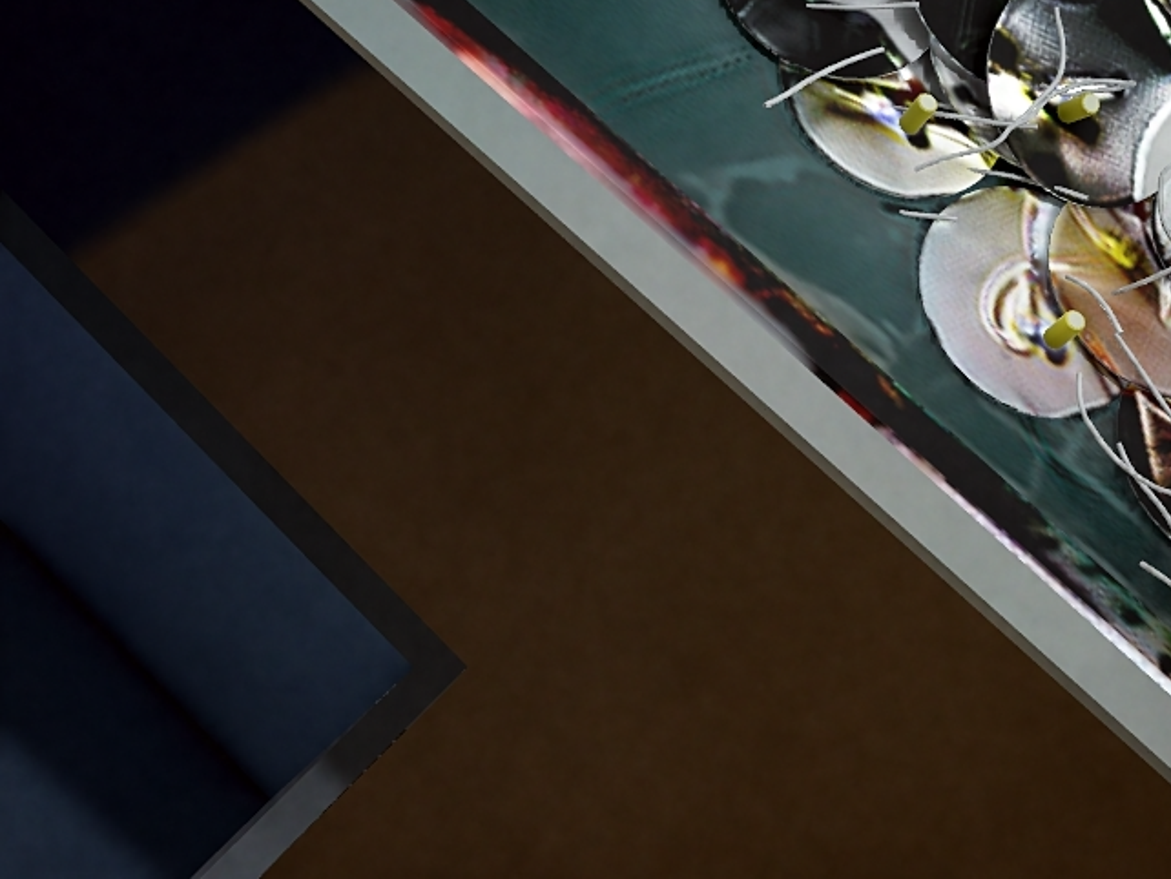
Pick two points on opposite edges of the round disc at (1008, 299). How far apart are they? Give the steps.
Actual span ≈ 7.6 cm
Edges: (970, 193), (1052, 419)
Span in the image = √((1052 - 970)² + (419 - 193)²) = 240 px
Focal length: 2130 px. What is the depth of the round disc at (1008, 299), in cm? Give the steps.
Depth = focal length × actual span / span in the image = 2130 × 7.6 / 240 = 67.5 cm
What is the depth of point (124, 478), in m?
1.093
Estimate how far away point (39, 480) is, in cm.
116.8
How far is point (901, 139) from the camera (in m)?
0.661
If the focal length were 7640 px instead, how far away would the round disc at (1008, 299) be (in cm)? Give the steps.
Depth = focal length × actual span / span in the image = 7640 × 7.6 / 240 = 241.9 cm
